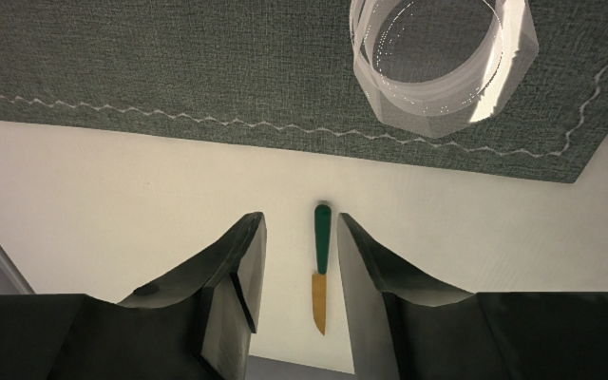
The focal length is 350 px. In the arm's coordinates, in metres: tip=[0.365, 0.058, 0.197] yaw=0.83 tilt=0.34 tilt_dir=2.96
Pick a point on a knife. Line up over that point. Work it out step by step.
Knife: at (321, 226)
Spot straight below the gripper: (331, 101)
Error right in the picture: about -0.006 m
Error up in the picture: about -0.109 m
Picture right, in the arm's axes = (cos(yaw), sin(yaw)) = (cos(0.83), sin(0.83)) = (0.675, 0.738)
Picture up, in the arm's axes = (-sin(yaw), cos(yaw)) = (-0.738, 0.675)
Move = error right * picture right + error up * picture up = -0.006 * (0.675, 0.738) + (-0.109) * (-0.738, 0.675) = (0.076, -0.078) m
Target = tip + move = (0.365, 0.058) + (0.076, -0.078) = (0.441, -0.020) m
Distance to move = sqrt(0.076^2 + (-0.078)^2) = 0.109 m
Lined up to begin with (within 0.02 m)? 0.109 >= 0.02, so no
